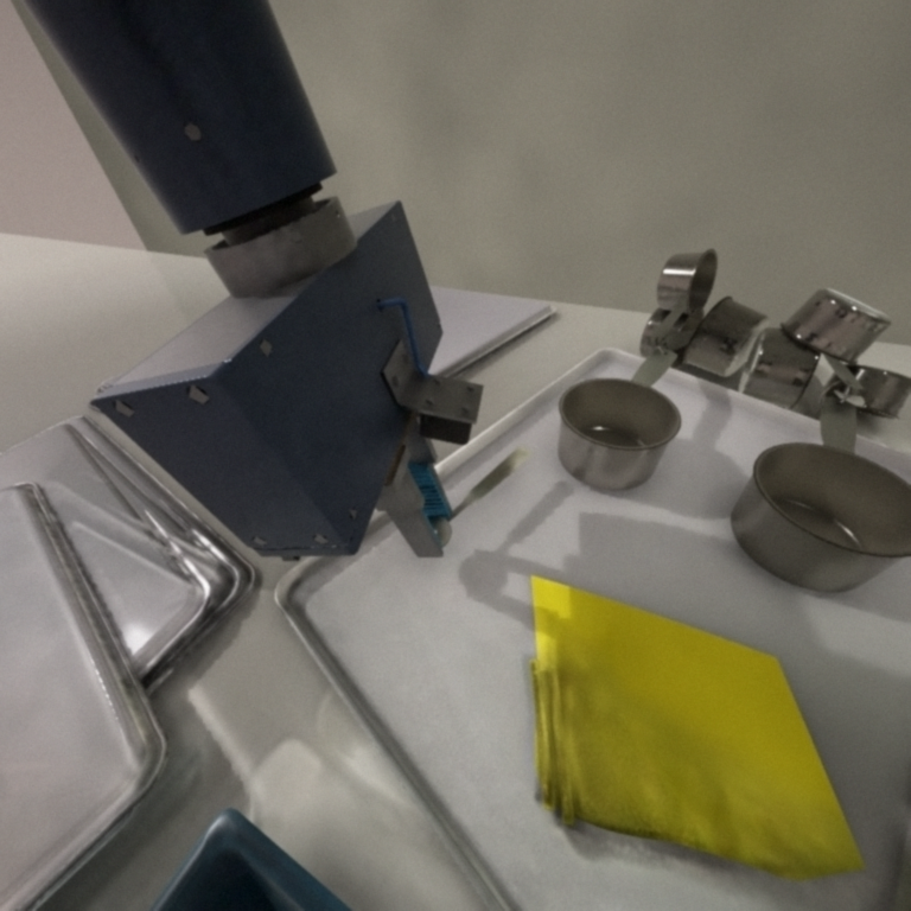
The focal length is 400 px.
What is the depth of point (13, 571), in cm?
26.2
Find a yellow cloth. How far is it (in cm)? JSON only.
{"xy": [639, 765], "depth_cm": 18.8}
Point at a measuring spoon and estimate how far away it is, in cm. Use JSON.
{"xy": [483, 490], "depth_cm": 28.7}
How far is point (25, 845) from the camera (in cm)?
15.9
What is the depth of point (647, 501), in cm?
31.0
